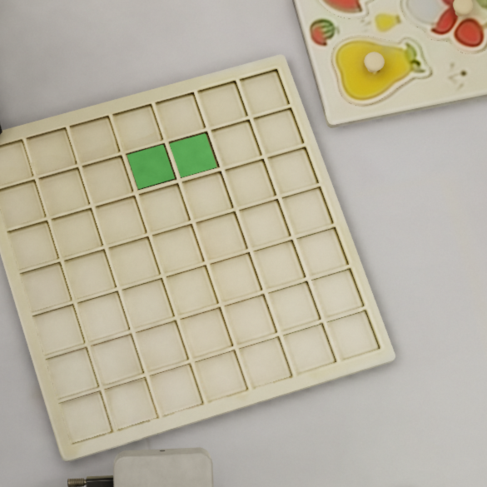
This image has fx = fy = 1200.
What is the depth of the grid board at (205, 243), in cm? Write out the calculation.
Actual span ≈ 21.5 cm
Opposite edges: (15, 301), (339, 204)
Apparent span = √((339 - 15)² + (301 - 204)²) = 338 px
Depth = focal length · actual span / apparent span = 1200 · 21.5 / 338 = 76.3 cm
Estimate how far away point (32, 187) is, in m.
0.767
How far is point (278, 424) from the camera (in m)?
0.740
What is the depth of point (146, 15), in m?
0.804
